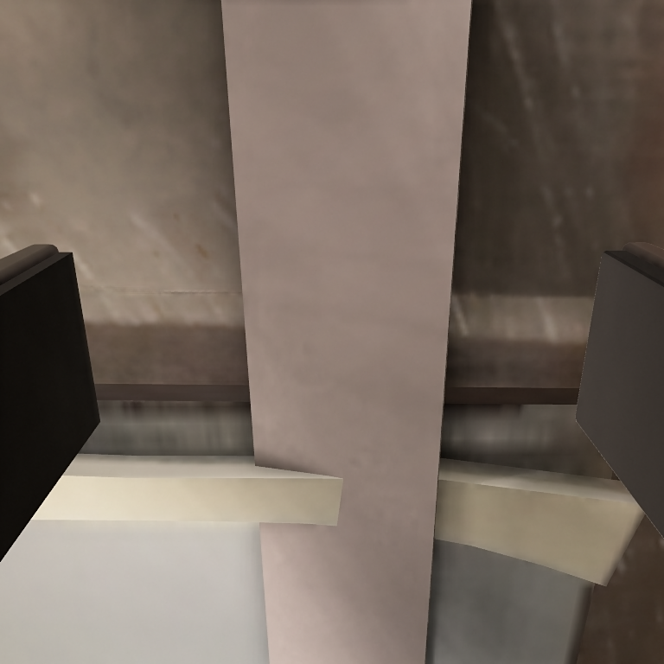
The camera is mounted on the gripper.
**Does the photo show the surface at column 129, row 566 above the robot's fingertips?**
No.

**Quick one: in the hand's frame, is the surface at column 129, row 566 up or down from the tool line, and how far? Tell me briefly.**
9.4 cm down.

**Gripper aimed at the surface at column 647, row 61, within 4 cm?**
no

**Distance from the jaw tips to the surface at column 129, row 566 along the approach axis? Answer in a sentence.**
I'd say 5.4 cm.

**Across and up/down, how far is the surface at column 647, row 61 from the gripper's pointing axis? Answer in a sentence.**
The sideways and vertical offset from the gripper's axis to the surface at column 647, row 61 is 7.3 cm to the right and 4.2 cm up.

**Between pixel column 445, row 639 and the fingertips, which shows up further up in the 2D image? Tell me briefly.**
In the 2D image, the fingertips appear further up.

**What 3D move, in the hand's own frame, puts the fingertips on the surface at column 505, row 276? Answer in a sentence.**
Move 4.5 cm to the right, 1.0 cm down and 7.0 cm forward.

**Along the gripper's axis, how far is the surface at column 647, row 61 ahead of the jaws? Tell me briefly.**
Around 7.0 cm to go.

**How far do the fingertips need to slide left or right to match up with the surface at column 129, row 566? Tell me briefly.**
Best guess: 6.1 cm to the left.

